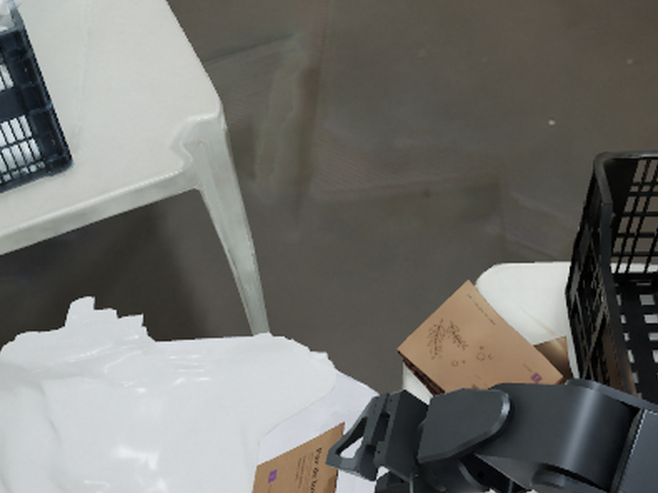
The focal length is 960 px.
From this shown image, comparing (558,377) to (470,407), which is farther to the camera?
(558,377)

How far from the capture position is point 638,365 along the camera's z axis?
1191 mm

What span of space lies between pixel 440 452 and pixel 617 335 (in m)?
0.395

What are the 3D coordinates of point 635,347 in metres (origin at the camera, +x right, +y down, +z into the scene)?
(0.389, 0.128, 1.210)

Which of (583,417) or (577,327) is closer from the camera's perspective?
(583,417)

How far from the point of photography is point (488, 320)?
4.029 feet

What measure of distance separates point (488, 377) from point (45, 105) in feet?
2.411

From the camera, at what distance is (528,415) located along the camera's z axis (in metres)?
0.653

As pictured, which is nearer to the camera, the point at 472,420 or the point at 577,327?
the point at 472,420

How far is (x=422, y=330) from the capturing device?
4.010 feet

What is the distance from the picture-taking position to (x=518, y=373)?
1172mm

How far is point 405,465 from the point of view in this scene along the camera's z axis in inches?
28.37

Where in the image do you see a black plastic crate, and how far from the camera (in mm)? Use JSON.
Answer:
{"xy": [587, 268], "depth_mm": 1171}

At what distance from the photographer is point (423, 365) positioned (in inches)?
46.84

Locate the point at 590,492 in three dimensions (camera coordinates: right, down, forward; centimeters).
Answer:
(16.7, 15.7, 60.8)

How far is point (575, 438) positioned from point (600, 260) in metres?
0.489

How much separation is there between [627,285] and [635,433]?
2.279 feet

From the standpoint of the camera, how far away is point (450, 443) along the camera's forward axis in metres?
0.683
